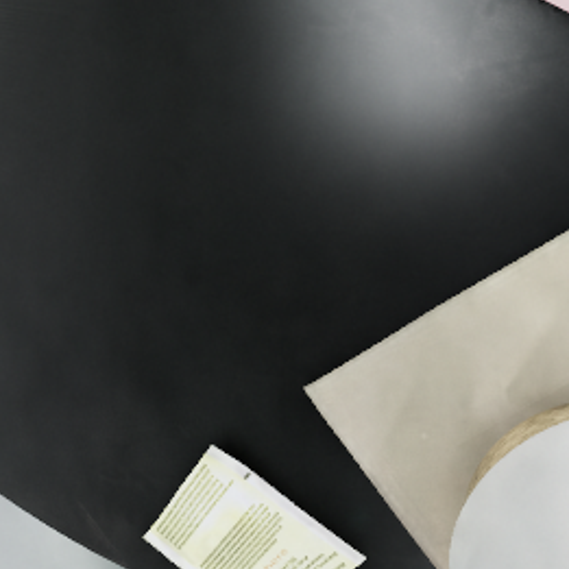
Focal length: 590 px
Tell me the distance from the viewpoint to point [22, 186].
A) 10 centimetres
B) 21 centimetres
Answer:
B)
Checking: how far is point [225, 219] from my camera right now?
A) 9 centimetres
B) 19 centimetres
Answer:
B)
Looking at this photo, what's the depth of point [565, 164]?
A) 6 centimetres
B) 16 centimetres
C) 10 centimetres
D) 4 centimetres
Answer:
B)
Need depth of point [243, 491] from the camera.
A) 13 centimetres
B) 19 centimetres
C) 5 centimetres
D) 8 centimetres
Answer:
B)
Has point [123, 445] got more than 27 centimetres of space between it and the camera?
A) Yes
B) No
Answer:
B)
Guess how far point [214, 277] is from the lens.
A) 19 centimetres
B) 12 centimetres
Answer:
A)
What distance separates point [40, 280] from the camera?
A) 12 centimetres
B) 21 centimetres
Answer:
B)
